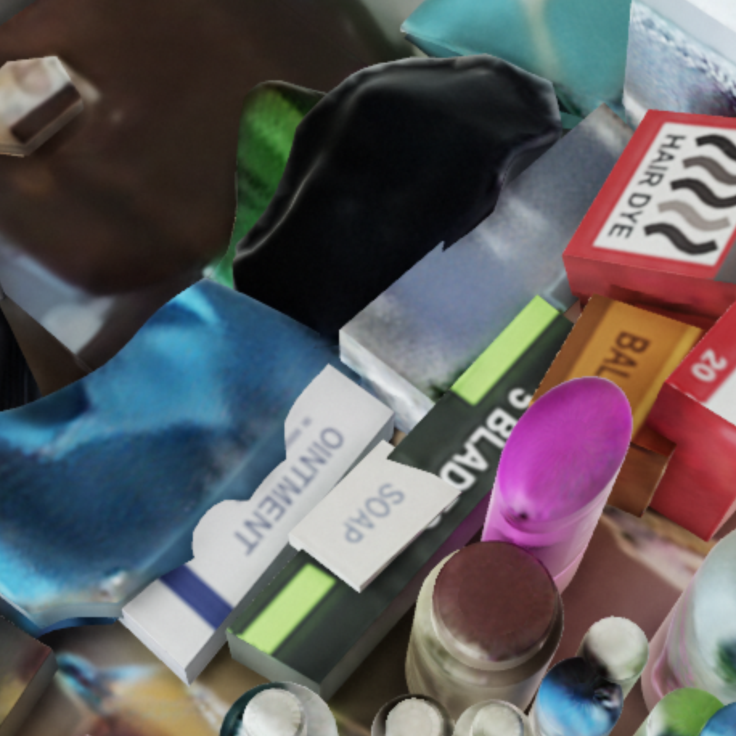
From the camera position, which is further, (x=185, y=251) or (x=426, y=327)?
(x=185, y=251)

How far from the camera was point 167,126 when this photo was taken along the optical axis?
3.827 feet

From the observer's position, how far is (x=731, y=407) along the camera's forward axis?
0.552 metres

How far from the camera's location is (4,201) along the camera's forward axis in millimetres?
1140

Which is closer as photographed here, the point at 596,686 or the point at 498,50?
the point at 596,686

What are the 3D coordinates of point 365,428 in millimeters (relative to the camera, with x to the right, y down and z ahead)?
(-1, 24, 631)

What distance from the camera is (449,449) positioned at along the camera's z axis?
61.4 centimetres

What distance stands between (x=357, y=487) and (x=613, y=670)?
13.8 centimetres

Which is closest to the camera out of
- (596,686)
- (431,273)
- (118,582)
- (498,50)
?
(596,686)

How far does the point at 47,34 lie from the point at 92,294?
0.224 metres

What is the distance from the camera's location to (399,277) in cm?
64.4

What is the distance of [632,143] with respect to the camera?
620 millimetres

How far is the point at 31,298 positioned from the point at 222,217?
0.474 ft

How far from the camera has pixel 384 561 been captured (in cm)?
59.2

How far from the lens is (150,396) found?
2.030 feet

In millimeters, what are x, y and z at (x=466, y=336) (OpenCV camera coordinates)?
(40, -13, 634)

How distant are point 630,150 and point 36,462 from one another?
0.852ft
